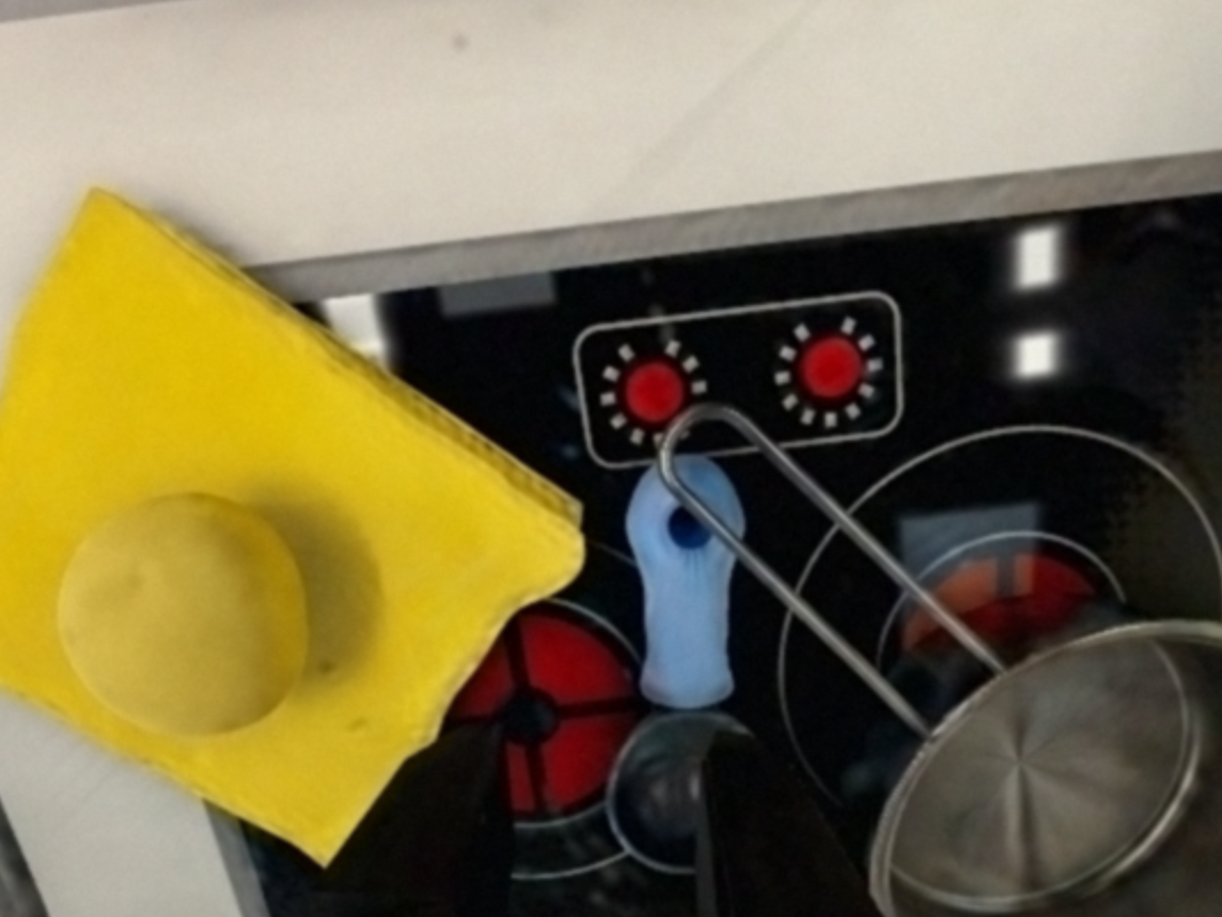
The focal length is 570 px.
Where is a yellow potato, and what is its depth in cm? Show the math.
Position in the image: (189, 661)
Edges: (182, 493), (182, 737)
Apparent span = 737 − 493 = 244 px
Physical span ≈ 4.0 cm
Distance = focal length × physical span ÷ apparent span = 570 × 4.0 ÷ 244 = 9.3 cm
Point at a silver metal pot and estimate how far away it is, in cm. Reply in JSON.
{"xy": [1032, 908], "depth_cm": 14.8}
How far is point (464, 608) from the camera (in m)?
0.12
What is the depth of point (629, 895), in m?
0.15
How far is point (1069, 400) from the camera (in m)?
0.12
